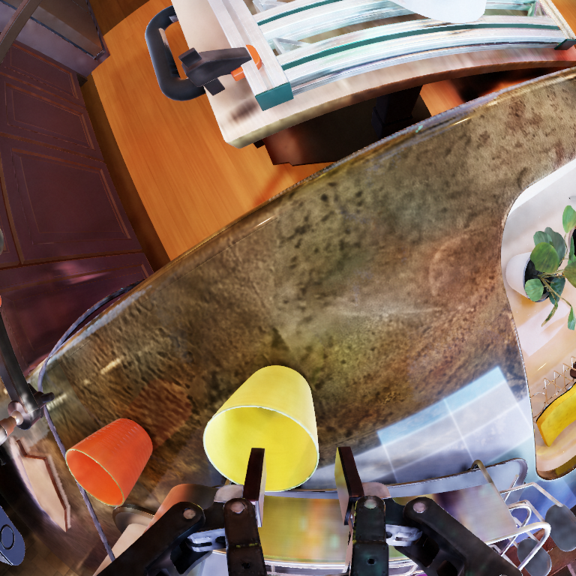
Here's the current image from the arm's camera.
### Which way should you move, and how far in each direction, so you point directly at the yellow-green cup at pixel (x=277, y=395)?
13 millimetres left and 17 millimetres up

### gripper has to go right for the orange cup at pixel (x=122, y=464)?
no

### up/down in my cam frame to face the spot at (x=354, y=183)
up

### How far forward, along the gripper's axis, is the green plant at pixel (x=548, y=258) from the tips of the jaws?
approximately 148 millimetres

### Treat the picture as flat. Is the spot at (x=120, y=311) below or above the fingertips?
above

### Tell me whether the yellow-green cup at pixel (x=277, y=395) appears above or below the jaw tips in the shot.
above

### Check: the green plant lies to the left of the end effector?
no

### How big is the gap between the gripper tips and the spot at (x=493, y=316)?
approximately 202 millimetres

